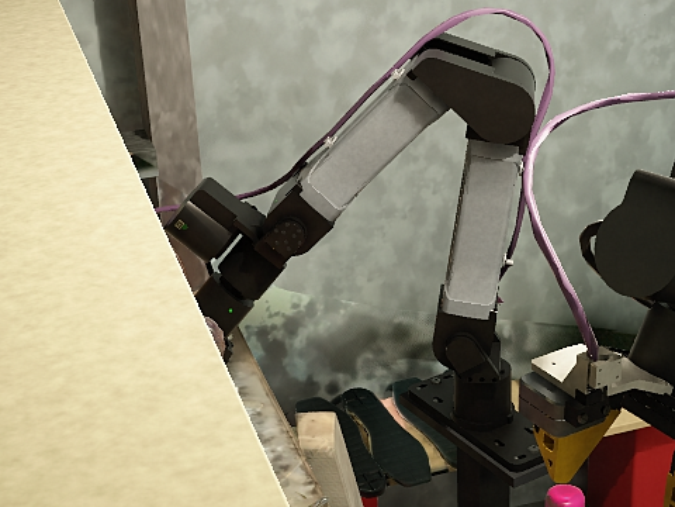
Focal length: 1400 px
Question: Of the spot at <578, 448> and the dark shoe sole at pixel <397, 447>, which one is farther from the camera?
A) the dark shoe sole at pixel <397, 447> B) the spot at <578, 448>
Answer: A) the dark shoe sole at pixel <397, 447>

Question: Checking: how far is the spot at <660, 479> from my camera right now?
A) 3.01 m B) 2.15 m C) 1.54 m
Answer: B) 2.15 m

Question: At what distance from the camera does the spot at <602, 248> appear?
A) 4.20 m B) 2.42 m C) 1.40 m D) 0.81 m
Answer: D) 0.81 m

